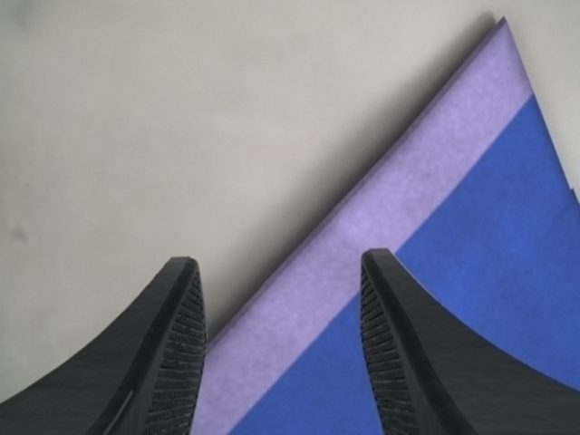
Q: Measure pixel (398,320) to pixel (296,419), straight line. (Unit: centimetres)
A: 12.5 centimetres.
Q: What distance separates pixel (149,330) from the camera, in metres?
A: 0.094 metres.
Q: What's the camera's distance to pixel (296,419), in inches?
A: 8.1 inches.
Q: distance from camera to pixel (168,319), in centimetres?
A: 9.9 centimetres.
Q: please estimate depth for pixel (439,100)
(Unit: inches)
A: 7.4 inches.
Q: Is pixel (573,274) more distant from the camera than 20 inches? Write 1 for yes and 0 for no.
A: 0
